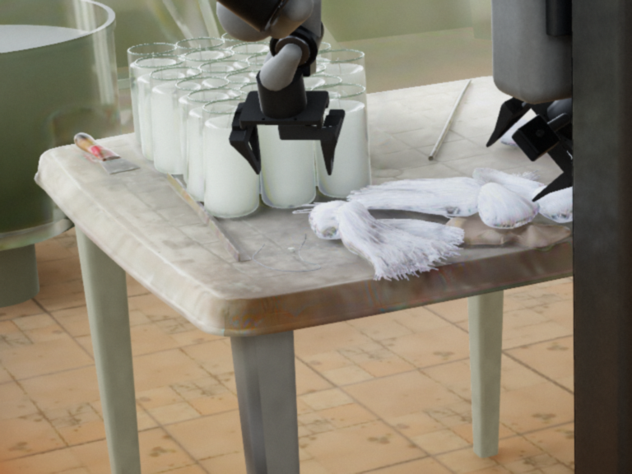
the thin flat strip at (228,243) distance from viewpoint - 7.7ft
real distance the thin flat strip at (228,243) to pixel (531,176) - 1.6ft
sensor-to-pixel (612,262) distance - 6.4ft
